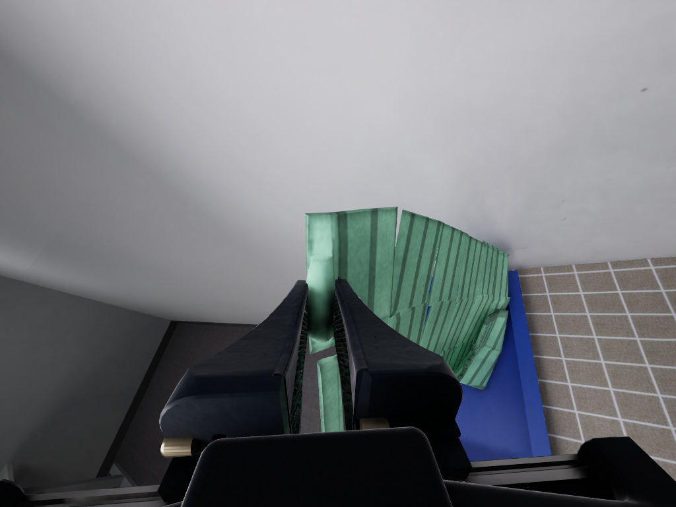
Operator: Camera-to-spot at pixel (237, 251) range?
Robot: About 27.5 in.
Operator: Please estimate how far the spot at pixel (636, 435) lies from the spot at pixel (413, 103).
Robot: That's roughly 21.6 in.
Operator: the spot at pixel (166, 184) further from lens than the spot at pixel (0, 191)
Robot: No.
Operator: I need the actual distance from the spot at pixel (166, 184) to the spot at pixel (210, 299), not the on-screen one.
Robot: I get 42.4 in.
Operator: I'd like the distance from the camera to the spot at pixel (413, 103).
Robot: I'd say 10.2 in.
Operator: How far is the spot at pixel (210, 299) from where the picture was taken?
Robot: Close to 54.5 in.
